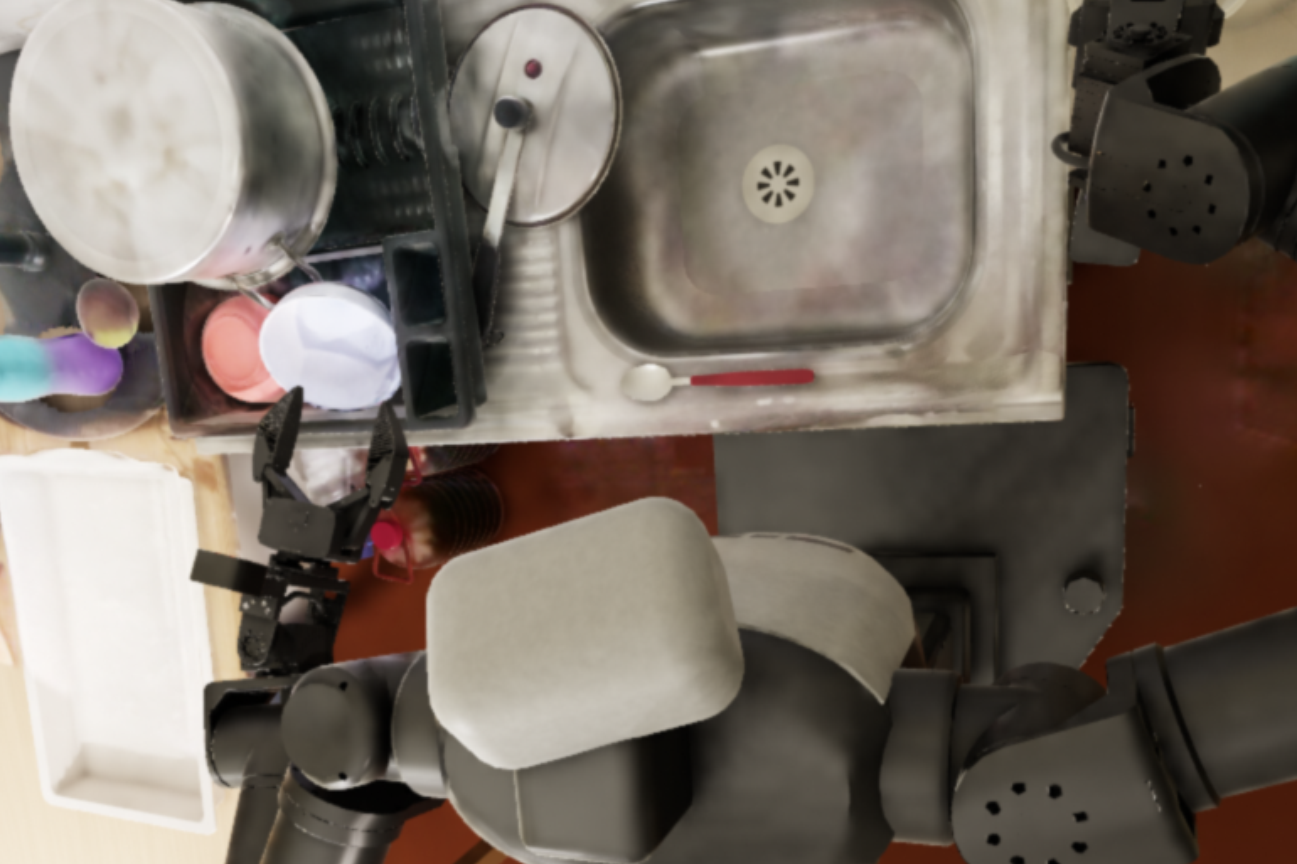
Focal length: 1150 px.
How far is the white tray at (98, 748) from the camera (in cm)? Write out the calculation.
Actual size ≈ 51.0 cm
Edges: (90, 449), (129, 820)
Apparent size = √((129 - 90)² + (820 - 449)²) = 373 px
Distance = focal length · actual size / apparent size = 1150 · 51.0 / 373 = 157.2 cm
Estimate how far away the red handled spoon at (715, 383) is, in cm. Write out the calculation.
Actual size ≈ 19.7 cm
Edges: (620, 383), (806, 383)
Apparent size = 806 - 620 = 186 px
Distance = focal length · actual size / apparent size = 1150 · 19.7 / 186 = 121.8 cm
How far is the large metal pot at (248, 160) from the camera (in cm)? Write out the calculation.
Actual size ≈ 25.7 cm
Edges: (150, 284), (193, 3)
Apparent size = √((193 - 150)² + (284 - 3)²) = 284 px
Distance = focal length · actual size / apparent size = 1150 · 25.7 / 284 = 104.1 cm
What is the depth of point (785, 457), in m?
1.698
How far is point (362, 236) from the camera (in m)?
1.262
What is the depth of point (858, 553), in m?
0.887
